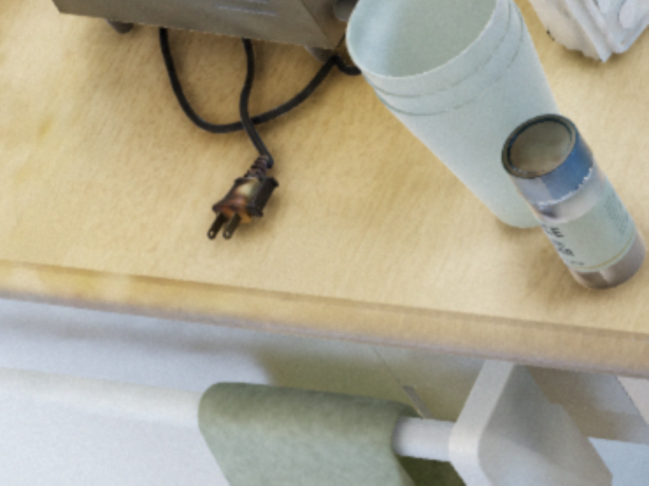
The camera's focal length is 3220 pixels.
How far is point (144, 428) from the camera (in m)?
2.167
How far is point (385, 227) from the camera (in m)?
1.879
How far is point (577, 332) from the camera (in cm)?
175.7
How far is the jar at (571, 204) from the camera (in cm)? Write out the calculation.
Real span ≈ 4.3 cm
Endpoints: (540, 223), (610, 181)
Apparent span = √((610 − 540)² + (223 − 181)²) = 82 px
Depth = focal length × real span ÷ apparent span = 3220 × 4.3 ÷ 82 = 168.9 cm
